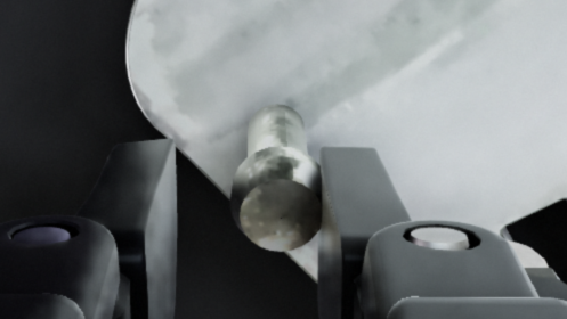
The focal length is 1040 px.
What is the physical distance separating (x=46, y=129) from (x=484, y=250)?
9.5 centimetres

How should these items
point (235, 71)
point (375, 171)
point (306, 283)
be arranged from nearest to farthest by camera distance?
point (375, 171) → point (235, 71) → point (306, 283)

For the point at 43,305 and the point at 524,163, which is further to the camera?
the point at 524,163

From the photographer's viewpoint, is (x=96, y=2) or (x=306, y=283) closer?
(x=96, y=2)

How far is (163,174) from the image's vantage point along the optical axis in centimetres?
11.2

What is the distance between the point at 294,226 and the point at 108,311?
0.145 feet

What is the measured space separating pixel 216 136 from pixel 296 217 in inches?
1.00

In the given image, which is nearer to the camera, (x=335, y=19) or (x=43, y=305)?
(x=43, y=305)

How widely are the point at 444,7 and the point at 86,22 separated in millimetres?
54

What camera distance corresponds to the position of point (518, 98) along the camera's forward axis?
137mm

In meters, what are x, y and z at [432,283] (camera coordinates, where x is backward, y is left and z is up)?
(-0.074, -0.011, -0.009)

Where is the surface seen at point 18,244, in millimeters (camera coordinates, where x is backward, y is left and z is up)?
(-80, 20, -7)

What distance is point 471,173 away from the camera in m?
0.14

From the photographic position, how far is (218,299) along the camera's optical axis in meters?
0.17

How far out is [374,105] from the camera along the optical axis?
0.14 m

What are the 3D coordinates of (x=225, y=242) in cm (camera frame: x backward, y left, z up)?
(-16.9, 0.9, -1.3)

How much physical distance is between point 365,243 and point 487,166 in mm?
54

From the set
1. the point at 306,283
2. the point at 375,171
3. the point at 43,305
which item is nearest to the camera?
the point at 43,305

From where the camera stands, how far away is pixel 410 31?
0.13m

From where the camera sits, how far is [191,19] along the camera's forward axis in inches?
5.14

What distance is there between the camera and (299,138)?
12.9cm

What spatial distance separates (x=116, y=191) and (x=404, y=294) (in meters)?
0.04

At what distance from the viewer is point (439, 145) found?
0.458 ft
